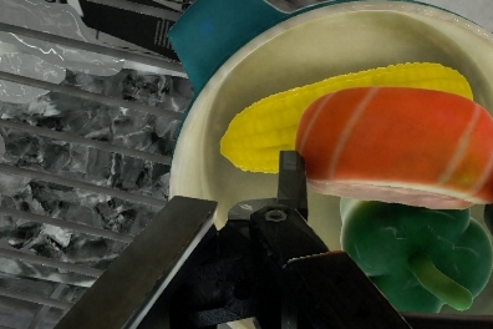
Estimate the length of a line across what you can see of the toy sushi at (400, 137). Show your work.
Real size ≈ 3.4 cm
Endpoints: (392, 202), (407, 87)
Size in the image = sqrt((407 - 392)^2 + (202 - 87)^2) = 116 px
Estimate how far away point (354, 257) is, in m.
0.19
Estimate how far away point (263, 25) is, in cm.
17.1
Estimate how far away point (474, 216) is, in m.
0.23
